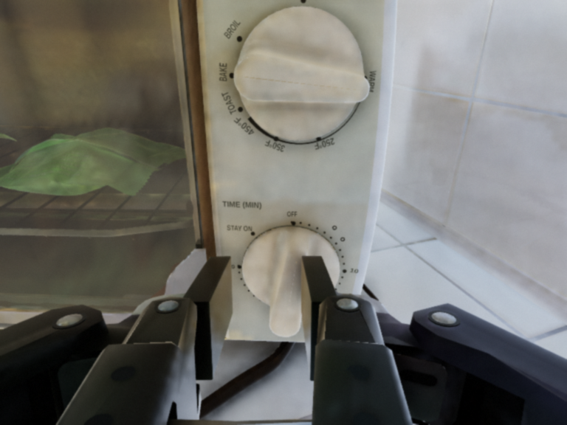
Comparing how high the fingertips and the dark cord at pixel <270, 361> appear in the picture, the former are higher.
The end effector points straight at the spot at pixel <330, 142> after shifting 2.2 centimeters to the right and 4.8 centimeters up.
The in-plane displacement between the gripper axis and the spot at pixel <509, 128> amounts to 15.4 centimeters to the right and 5.6 centimeters up.
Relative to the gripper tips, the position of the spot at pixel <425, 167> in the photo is higher.
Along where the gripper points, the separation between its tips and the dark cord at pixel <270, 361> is 4.1 centimeters.
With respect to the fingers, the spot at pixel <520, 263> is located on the right.
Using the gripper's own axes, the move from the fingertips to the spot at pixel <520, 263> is 16.6 centimeters to the right, 3.4 centimeters down and 11.7 centimeters forward.
